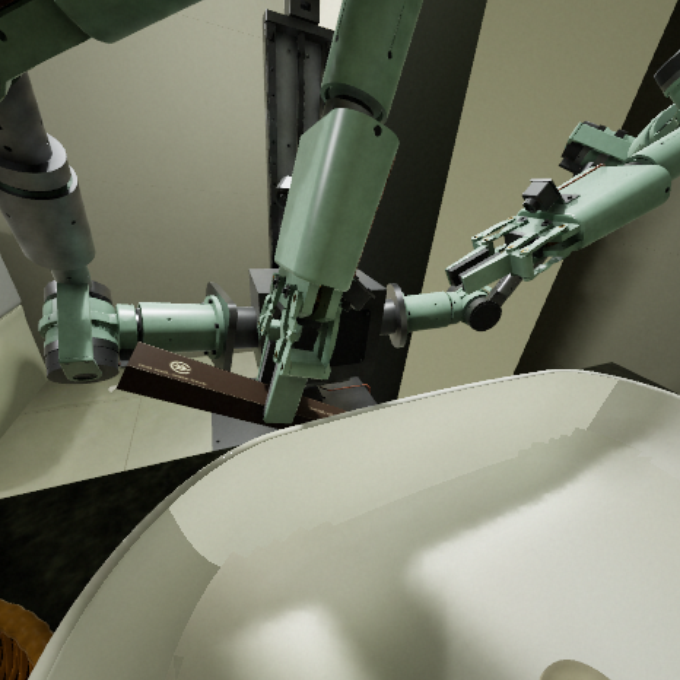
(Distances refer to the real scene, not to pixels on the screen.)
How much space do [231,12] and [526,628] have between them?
6.386 ft

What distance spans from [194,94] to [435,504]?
1769mm

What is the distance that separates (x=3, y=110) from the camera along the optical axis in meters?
0.267

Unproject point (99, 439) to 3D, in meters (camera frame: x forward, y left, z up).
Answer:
(1.269, 0.991, -0.420)

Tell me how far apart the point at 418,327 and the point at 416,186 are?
2.066ft

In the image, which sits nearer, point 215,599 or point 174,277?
point 215,599

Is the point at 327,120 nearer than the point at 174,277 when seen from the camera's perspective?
Yes

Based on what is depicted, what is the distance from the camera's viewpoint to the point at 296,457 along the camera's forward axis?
194 mm

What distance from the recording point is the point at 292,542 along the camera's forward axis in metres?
0.197

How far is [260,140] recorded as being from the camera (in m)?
1.511

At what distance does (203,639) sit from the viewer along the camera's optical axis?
0.472 ft

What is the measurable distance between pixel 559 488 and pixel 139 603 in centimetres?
32.5

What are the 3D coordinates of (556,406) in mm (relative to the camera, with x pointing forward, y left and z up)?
(294, -221, -69)

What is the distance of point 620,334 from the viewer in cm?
126.2

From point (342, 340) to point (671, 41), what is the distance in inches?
64.85

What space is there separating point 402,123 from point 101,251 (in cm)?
145.4

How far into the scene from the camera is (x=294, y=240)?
20.5cm

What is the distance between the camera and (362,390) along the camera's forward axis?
3.621ft

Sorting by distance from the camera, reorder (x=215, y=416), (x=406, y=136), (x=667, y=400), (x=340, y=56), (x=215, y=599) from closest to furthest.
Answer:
(x=215, y=599)
(x=340, y=56)
(x=667, y=400)
(x=215, y=416)
(x=406, y=136)

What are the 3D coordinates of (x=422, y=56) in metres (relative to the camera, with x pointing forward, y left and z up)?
(1.015, -0.273, 0.926)

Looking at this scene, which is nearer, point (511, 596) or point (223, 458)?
point (223, 458)

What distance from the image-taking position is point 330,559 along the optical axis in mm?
200

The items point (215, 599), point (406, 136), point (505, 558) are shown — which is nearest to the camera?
point (215, 599)
